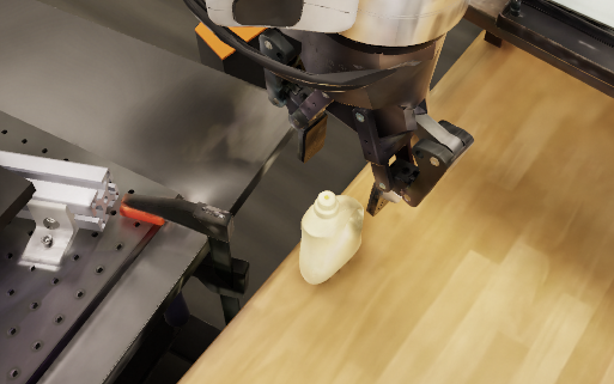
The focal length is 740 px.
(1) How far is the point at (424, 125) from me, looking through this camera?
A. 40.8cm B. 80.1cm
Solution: A.
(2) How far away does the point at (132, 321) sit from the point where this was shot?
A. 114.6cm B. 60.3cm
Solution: B.
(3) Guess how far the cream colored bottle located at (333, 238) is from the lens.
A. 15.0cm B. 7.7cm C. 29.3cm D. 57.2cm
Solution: D.
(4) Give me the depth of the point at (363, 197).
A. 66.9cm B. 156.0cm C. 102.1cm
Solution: A.
